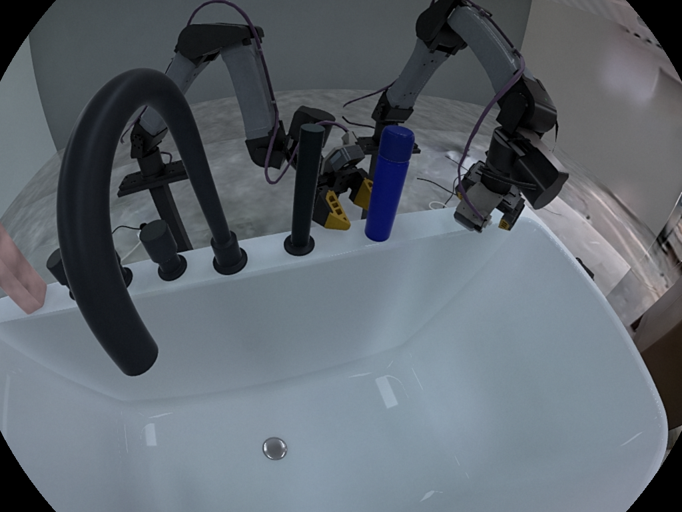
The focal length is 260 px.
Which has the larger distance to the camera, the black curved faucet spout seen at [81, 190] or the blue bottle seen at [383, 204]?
blue bottle
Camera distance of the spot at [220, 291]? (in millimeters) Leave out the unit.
364
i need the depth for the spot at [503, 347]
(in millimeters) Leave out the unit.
542
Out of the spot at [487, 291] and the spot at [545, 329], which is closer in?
spot at [545, 329]
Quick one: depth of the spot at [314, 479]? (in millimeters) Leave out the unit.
509
